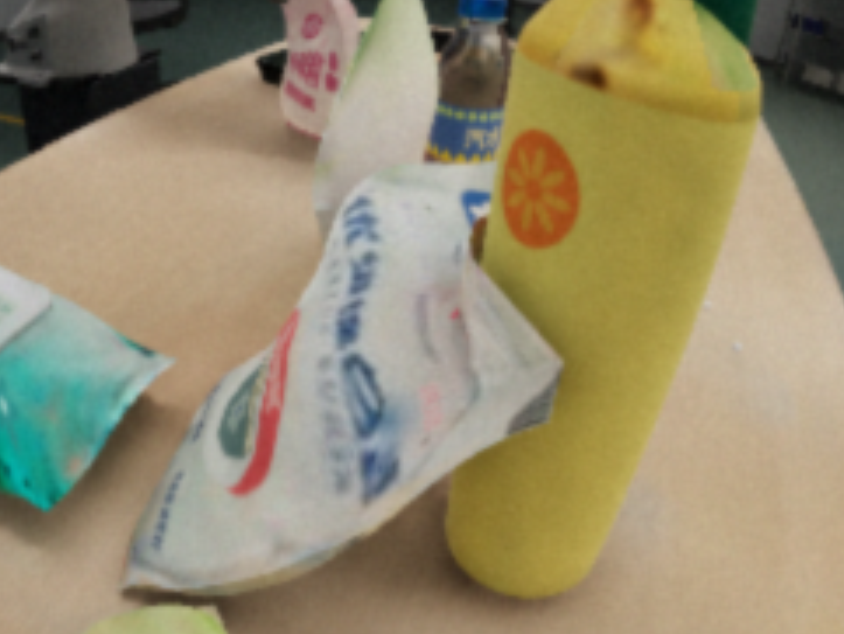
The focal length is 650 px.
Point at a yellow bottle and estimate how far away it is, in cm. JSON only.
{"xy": [625, 82], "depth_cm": 12.1}
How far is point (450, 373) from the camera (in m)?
0.175
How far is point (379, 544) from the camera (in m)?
0.238
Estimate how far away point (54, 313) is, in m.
0.244
